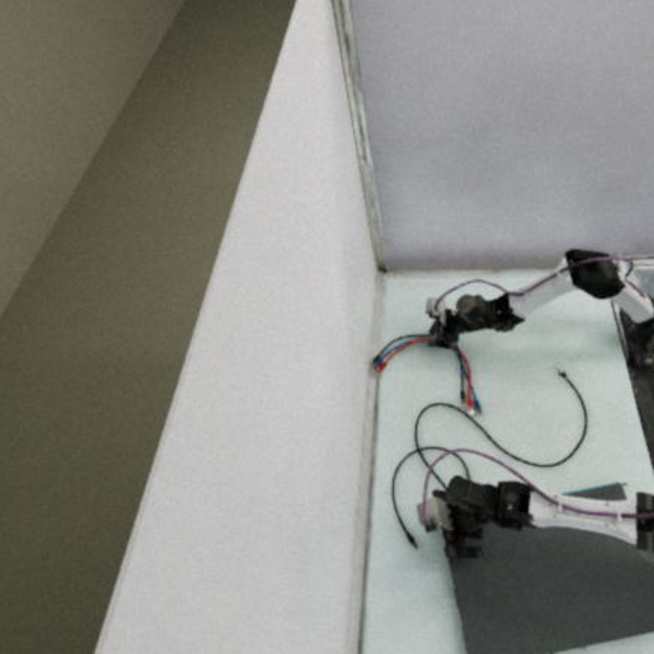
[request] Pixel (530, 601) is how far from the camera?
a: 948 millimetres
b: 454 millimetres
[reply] a
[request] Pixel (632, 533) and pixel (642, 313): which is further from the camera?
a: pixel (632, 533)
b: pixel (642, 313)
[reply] b
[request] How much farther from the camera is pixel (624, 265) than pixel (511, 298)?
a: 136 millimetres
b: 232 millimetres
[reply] b
